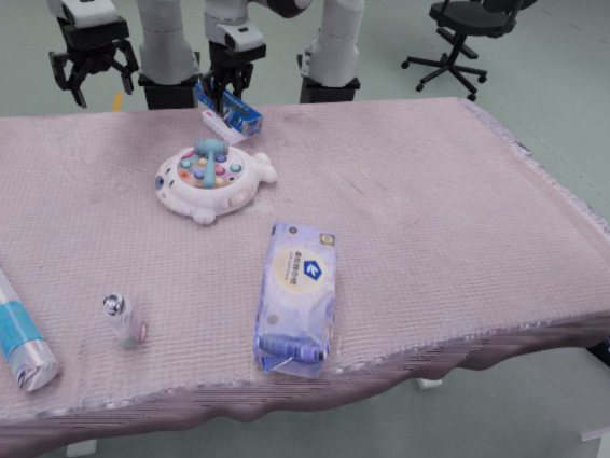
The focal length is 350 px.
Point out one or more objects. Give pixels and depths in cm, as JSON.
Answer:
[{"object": "white game board", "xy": [180, 170], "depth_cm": 68.0}, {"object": "purple tissue pack", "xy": [291, 308], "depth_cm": 47.6}, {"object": "teal toy hammer", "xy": [209, 149], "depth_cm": 69.3}, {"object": "blue long box", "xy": [231, 111], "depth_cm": 78.3}, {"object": "small white bottle", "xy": [135, 331], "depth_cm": 47.6}]

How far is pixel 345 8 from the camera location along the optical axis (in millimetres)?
912

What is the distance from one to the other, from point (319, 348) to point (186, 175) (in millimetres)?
427

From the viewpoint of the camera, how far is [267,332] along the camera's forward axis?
45.4 centimetres

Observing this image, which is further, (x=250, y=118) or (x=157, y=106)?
(x=157, y=106)

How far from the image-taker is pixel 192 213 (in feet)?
2.153

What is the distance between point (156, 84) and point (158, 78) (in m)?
0.024

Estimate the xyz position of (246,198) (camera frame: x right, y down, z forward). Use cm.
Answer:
(-11.9, -6.1, 68.8)

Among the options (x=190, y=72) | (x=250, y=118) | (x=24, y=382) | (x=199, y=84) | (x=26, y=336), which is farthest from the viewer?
(x=190, y=72)

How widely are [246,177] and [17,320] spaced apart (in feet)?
1.448

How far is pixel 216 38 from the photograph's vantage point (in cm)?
66.3

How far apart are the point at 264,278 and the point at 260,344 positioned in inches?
3.83

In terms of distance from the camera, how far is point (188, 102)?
1.014 m

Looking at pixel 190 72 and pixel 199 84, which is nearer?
pixel 199 84

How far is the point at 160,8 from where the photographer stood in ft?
2.692

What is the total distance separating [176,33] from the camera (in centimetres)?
88.7

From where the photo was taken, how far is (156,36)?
86.8 centimetres

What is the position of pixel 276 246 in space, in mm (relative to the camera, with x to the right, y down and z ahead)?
(-45, 27, 543)
